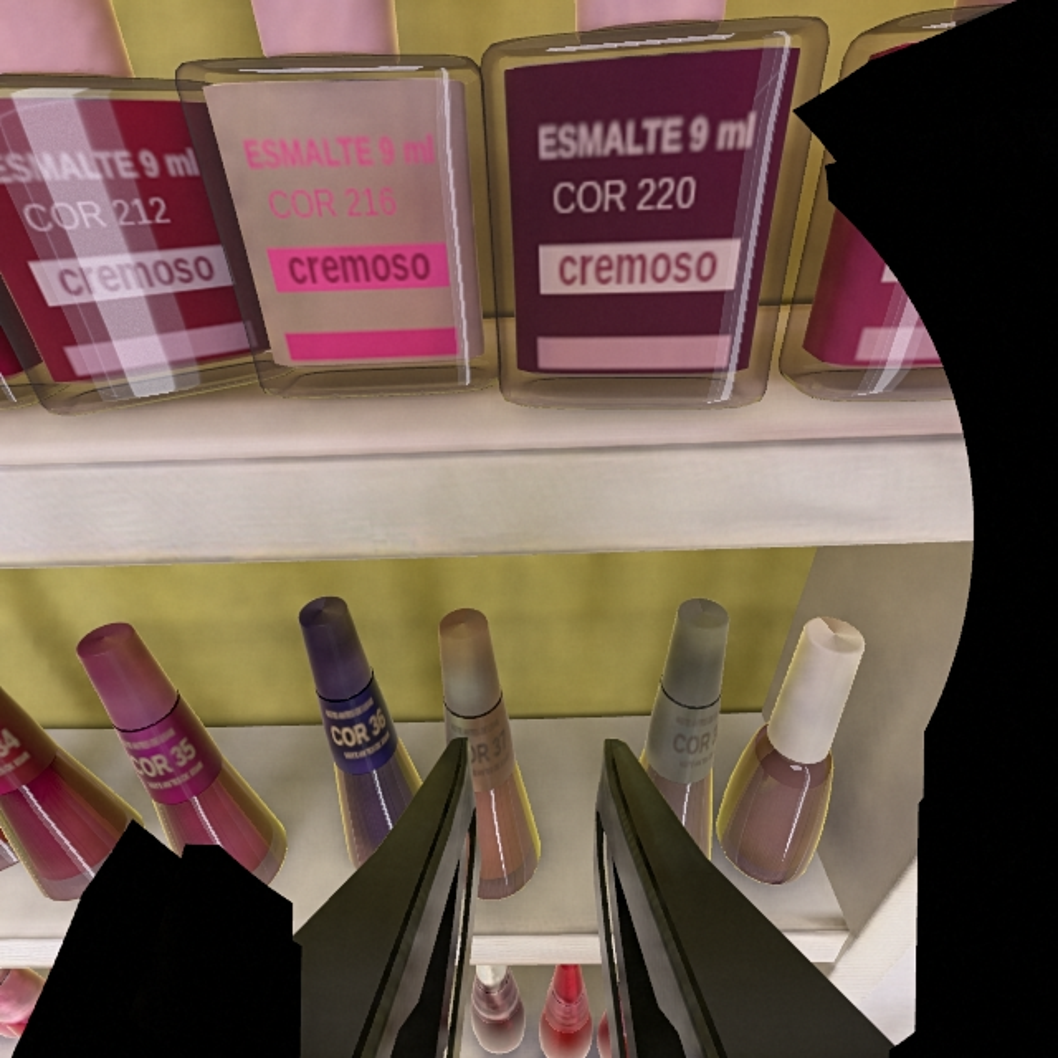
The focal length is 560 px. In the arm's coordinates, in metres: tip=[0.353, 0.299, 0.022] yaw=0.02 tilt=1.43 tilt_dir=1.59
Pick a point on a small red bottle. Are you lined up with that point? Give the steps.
Small red bottle: at (571, 1005)
Spot straight below the gripper: (532, 961)
Error right in the picture ≈ 0.014 m
Error up in the picture ≈ 0.009 m, after correcting for the viewing angle (in raw pixels, the point is below the landing spot)
Picture right, in the arm's axes = (cos(yaw), sin(yaw)) = (cos(0.02), sin(0.02)) = (1.000, 0.020)
Picture up, in the arm's axes = (-sin(yaw), cos(yaw)) = (-0.020, 1.000)
Move = error right * picture right + error up * picture up = 0.014 * (1.000, 0.020) + 0.009 * (-0.020, 1.000) = (0.014, 0.009) m
Target = tip + move = (0.353, 0.299) + (0.014, 0.009) = (0.367, 0.308) m
Distance to move = sqrt(0.014^2 + 0.009^2) = 0.017 m
Lined up (within 0.02 m)? 0.017 < 0.02, so yes
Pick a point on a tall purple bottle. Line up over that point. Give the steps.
Tall purple bottle: at (379, 802)
Spot straight below the gripper: (532, 961)
Error right in the picture ≈ -0.040 m
Error up in the picture ≈ 0.019 m
Picture right, in the arm's axes = (cos(yaw), sin(yaw)) = (cos(0.02), sin(0.02)) = (1.000, 0.020)
Picture up, in the arm's axes = (-sin(yaw), cos(yaw)) = (-0.020, 1.000)
Move = error right * picture right + error up * picture up = -0.040 * (1.000, 0.020) + 0.019 * (-0.020, 1.000) = (-0.040, 0.018) m
Target = tip + move = (0.353, 0.299) + (-0.040, 0.018) = (0.313, 0.317) m
Distance to move = sqrt((-0.040)^2 + 0.018^2) = 0.044 m
Lined up before moving (within 0.02 m)? 0.044 >= 0.02, so no
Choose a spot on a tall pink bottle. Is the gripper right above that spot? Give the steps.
Tall pink bottle: at (151, 726)
Spot straight below the gripper: (532, 961)
Error right in the picture ≈ -0.085 m
Error up in the picture ≈ 0.016 m
Picture right, in the arm's axes = (cos(yaw), sin(yaw)) = (cos(0.02), sin(0.02)) = (1.000, 0.020)
Picture up, in the arm's axes = (-sin(yaw), cos(yaw)) = (-0.020, 1.000)
Move = error right * picture right + error up * picture up = -0.085 * (1.000, 0.020) + 0.016 * (-0.020, 1.000) = (-0.085, 0.014) m
Target = tip + move = (0.353, 0.299) + (-0.085, 0.014) = (0.268, 0.313) m
Distance to move = sqrt((-0.085)^2 + 0.014^2) = 0.086 m
Lined up (within 0.02 m)? 0.086 >= 0.02, so no
